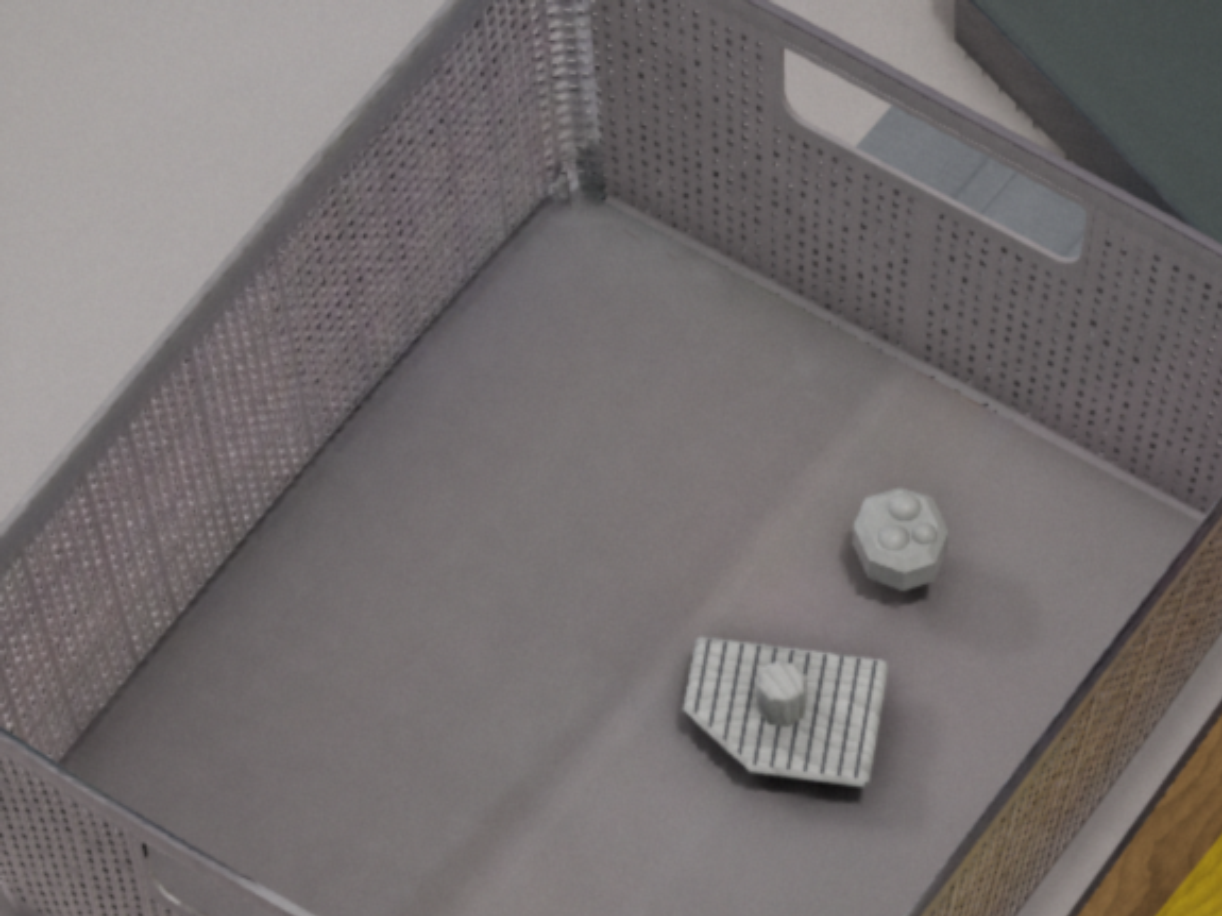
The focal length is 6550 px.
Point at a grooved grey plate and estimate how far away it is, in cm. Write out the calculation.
Location: (802, 727)
Edge pixels: (684, 699), (879, 724)
Size in pixels = sqrt((879 - 684)**2 + (724 - 699)**2) = 197 px
Actual size ~ 5.8 cm
Distance = focal length * actual size / size in pixels = 6550 * 5.8 / 197 = 192.8 cm
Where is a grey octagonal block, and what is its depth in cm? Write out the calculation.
Location: (887, 540)
Edge pixels: (854, 521), (945, 555)
Size in pixels = sqrt((945 - 854)**2 + (555 - 521)**2) = 97 px
Actual size ~ 2.9 cm
Distance = focal length * actual size / size in pixels = 6550 * 2.9 / 97 = 195.8 cm
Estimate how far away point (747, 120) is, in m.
1.99
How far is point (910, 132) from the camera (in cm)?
208.8
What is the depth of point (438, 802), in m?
1.94
